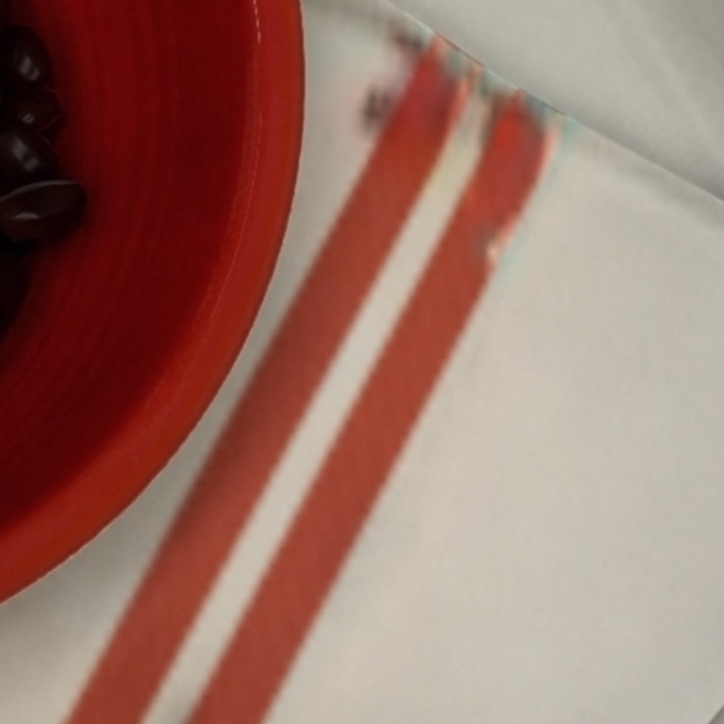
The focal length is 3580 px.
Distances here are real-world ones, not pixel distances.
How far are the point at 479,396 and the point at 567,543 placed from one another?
2.4 centimetres

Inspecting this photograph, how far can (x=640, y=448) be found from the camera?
1.678 feet

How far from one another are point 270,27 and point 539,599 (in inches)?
3.78

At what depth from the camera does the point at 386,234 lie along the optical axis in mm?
511

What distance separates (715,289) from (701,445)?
0.081 ft

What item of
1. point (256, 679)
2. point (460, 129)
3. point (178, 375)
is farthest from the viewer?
point (460, 129)

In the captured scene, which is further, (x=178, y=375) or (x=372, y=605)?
(x=372, y=605)

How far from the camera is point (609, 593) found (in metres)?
0.50

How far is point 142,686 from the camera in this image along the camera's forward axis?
483 millimetres

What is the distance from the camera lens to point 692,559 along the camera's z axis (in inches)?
19.96

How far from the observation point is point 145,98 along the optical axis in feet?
1.53

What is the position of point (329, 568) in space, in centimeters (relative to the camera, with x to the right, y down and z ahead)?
(-0.5, 2.9, 49.5)

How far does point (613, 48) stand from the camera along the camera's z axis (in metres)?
0.54

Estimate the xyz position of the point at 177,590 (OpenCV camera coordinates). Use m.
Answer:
(-0.025, 0.031, 0.489)

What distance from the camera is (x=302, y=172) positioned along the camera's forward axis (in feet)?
1.67

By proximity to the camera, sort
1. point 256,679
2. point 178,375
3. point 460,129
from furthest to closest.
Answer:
point 460,129, point 256,679, point 178,375

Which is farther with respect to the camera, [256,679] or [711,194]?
[711,194]

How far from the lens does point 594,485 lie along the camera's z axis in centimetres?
50.8

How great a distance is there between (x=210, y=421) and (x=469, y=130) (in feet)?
0.20

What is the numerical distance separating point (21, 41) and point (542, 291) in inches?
3.44

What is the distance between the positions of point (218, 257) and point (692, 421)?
0.322 feet

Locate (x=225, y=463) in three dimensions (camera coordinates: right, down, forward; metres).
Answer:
(-0.019, 0.014, 0.495)
